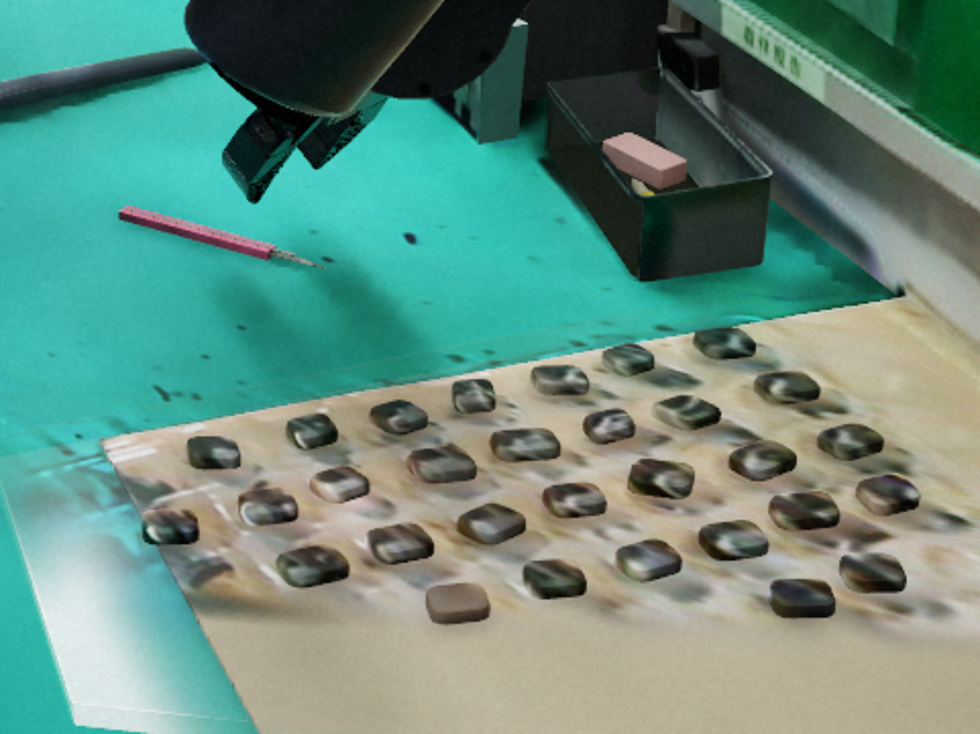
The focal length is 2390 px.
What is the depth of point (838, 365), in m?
1.354
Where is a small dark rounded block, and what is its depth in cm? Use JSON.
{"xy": [807, 594], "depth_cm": 114.5}
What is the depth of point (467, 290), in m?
1.439
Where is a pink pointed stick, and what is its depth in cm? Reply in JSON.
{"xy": [255, 245], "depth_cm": 147.5}
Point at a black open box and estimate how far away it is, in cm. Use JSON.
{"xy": [685, 217], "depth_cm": 143.3}
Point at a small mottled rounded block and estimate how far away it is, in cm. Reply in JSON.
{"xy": [353, 486], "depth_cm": 122.7}
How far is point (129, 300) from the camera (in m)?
1.426
